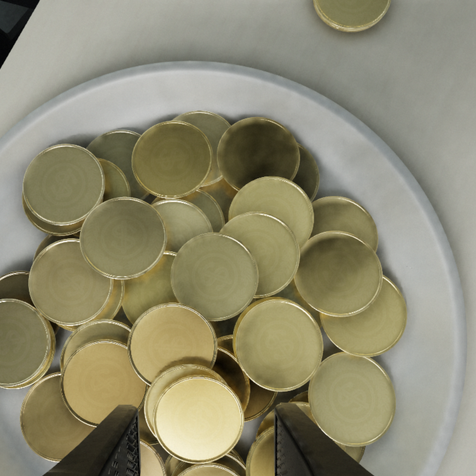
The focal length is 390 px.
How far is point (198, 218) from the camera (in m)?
0.157
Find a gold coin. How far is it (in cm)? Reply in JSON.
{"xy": [201, 427], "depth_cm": 14.5}
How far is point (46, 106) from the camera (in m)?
0.155
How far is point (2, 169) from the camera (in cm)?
15.7
